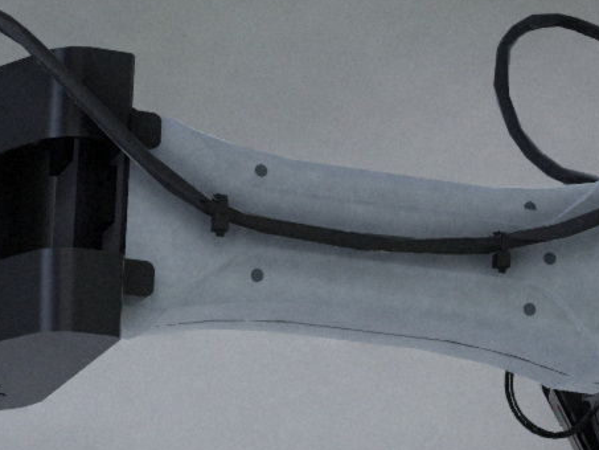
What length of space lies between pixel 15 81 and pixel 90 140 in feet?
0.097

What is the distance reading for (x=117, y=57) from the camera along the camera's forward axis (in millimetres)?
853

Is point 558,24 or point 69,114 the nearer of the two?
point 69,114

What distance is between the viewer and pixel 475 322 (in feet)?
2.896

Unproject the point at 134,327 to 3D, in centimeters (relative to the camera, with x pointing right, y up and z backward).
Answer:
(-5.1, -3.2, -86.3)

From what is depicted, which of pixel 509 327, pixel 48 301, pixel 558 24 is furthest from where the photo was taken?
pixel 558 24

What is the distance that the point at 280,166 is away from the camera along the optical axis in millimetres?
868

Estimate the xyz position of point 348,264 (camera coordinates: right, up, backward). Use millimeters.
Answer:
(15, -12, -866)

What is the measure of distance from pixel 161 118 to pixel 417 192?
86 millimetres

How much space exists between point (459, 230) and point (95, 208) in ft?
0.378

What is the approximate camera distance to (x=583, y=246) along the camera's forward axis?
0.895 m

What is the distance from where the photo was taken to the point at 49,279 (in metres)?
0.831

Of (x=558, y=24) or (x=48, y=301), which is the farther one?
(x=558, y=24)

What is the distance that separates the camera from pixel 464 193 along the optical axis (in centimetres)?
88.8

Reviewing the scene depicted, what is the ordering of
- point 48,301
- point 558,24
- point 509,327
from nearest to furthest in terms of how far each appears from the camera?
point 48,301
point 509,327
point 558,24

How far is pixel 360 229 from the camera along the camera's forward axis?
2.852 ft

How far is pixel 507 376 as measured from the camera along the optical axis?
3.416 ft

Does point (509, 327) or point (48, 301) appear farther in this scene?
point (509, 327)

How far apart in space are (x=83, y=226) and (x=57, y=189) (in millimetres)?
30

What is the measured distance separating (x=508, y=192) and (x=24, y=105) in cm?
15.9

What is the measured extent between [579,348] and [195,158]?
14.0 cm

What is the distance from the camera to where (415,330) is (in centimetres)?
89.0

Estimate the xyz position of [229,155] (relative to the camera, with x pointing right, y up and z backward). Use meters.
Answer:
(-0.022, 0.021, -0.863)
